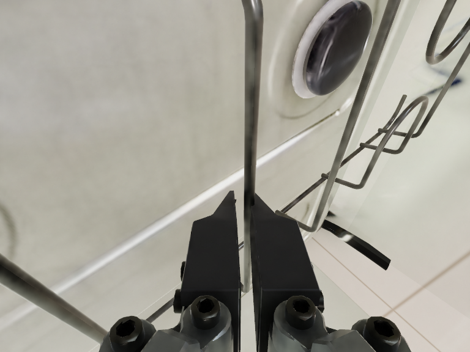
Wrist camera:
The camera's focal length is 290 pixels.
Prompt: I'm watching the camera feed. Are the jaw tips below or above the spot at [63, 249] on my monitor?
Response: above

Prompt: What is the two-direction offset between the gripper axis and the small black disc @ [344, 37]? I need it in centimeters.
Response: 6.5 centimeters to the right, 6.0 centimeters up

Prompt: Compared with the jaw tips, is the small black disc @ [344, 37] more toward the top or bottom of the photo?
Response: top

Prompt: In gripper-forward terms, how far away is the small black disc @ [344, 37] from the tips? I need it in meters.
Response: 0.095 meters

